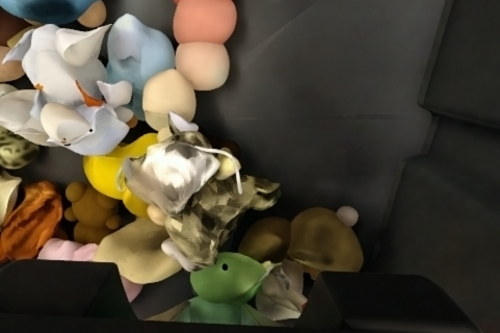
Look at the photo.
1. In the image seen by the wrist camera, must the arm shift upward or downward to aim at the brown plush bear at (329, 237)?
up
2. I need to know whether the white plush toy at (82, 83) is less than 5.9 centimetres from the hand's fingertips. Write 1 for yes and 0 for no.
0
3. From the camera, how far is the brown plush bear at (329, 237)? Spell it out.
thirteen centimetres
